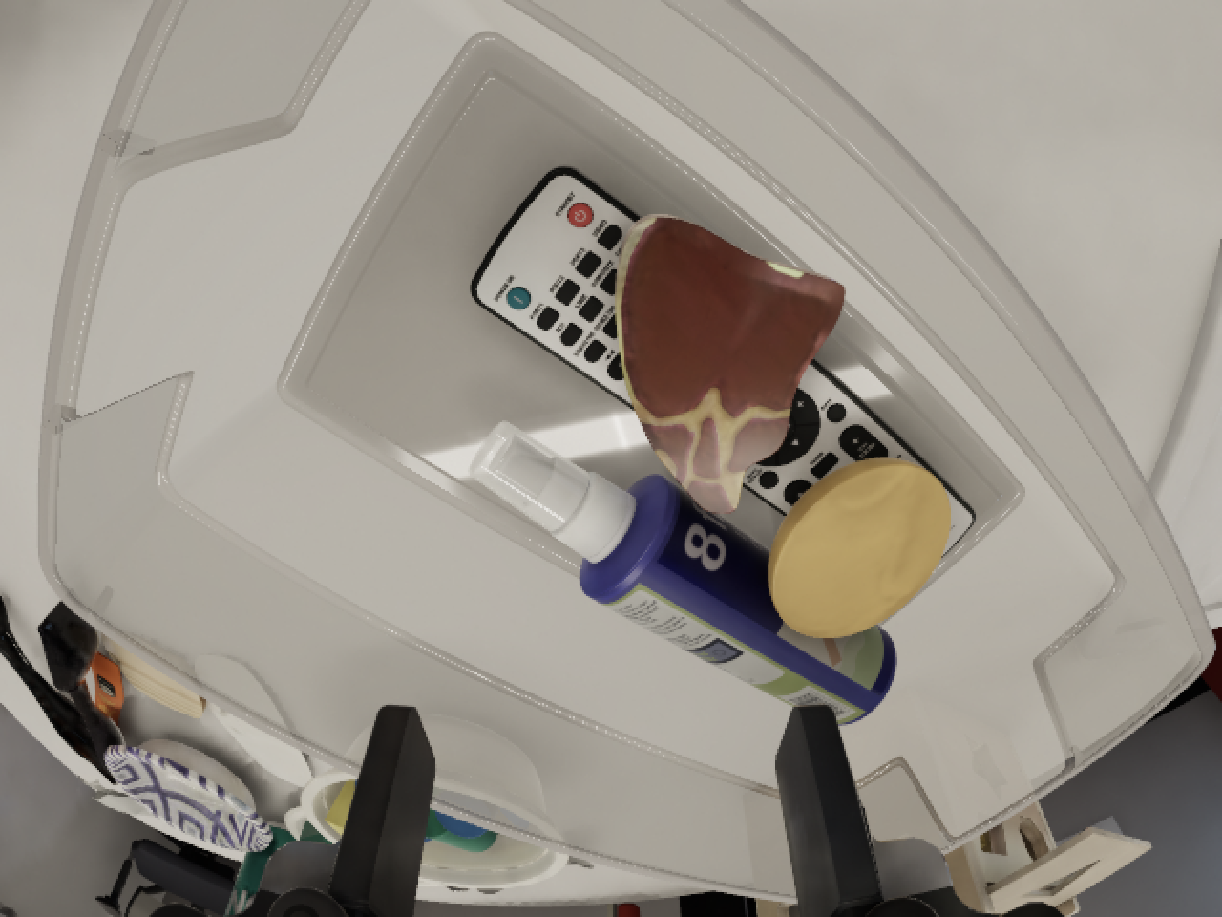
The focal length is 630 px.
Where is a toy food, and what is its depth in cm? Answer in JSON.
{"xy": [873, 543], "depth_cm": 20.1}
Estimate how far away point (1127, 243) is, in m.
0.185
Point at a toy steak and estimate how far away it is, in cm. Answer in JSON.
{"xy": [720, 321], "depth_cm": 17.2}
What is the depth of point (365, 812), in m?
0.079
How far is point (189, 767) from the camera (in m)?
0.346
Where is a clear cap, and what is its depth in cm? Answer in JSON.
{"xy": [503, 465], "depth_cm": 19.8}
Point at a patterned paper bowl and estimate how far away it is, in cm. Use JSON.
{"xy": [180, 793], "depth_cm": 40.3}
